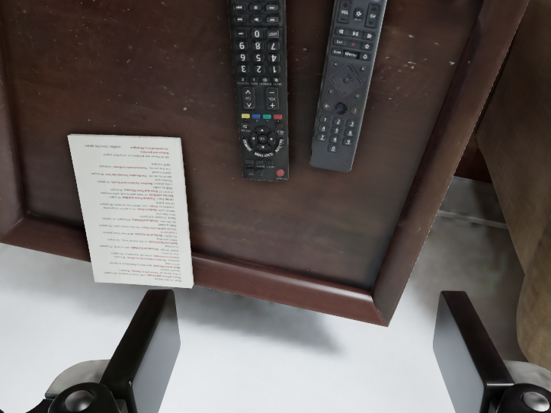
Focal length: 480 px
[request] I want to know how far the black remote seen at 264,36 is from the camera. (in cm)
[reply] 44.0
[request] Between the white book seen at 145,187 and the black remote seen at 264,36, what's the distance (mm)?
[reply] 223
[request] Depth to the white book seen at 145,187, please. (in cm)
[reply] 55.6
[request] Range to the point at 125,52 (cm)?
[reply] 49.3
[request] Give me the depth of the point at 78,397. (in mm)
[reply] 97
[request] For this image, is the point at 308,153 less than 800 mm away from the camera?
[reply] Yep.
